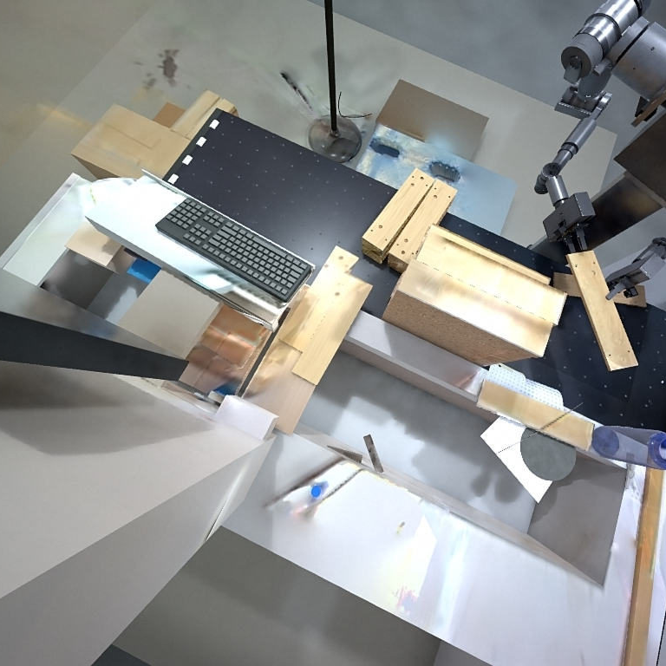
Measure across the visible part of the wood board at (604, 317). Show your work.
Physical size ≈ 38.0 cm
Endpoints: (580, 252), (623, 367)
Size in pixels = √((623 − 580)² + (367 − 252)²) = 123 px
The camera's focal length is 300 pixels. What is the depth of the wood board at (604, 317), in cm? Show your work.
Distance = focal length × physical size ÷ size in pixels = 300 × 38.0 ÷ 123 = 92.7 cm
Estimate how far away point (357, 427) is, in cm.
126.8
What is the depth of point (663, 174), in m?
0.805
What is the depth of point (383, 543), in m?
0.859
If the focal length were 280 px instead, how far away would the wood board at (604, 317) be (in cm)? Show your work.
Distance = focal length × physical size ÷ size in pixels = 280 × 38.0 ÷ 123 = 86.5 cm
